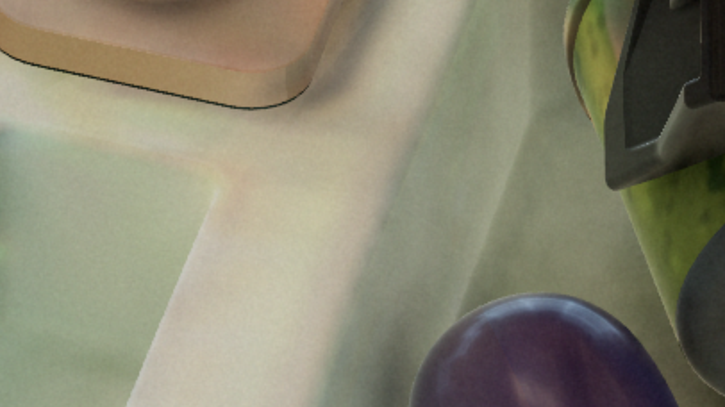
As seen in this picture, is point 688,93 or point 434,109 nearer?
point 688,93

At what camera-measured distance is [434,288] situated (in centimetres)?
70.6

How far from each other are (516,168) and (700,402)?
0.057 metres

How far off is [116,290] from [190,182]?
0.084 ft

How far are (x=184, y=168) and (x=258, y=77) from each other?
0.059 ft

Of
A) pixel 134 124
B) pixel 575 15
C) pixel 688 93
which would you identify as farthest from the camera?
pixel 575 15

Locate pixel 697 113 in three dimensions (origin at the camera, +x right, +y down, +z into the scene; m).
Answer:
(0.046, -0.012, 0.635)

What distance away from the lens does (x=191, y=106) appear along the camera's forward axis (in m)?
0.677

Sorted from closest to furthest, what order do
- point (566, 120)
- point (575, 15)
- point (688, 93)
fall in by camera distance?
1. point (688, 93)
2. point (575, 15)
3. point (566, 120)

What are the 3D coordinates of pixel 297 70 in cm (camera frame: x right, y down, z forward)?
(-1.0, -2.0, 67.7)

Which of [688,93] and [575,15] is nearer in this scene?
[688,93]

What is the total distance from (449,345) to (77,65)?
69 mm

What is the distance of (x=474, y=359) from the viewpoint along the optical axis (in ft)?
2.203

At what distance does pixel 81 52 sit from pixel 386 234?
5.4 centimetres

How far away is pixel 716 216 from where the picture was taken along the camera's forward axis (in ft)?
2.224

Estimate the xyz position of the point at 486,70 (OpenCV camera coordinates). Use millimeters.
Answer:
(19, -21, 720)

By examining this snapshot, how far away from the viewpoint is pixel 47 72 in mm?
680

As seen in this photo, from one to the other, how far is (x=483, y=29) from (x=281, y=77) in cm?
4.9

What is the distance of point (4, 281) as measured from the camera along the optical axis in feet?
2.261

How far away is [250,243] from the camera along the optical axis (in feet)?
2.150

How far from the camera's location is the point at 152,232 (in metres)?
0.676

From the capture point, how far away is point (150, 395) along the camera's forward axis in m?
0.631

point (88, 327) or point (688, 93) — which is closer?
point (688, 93)
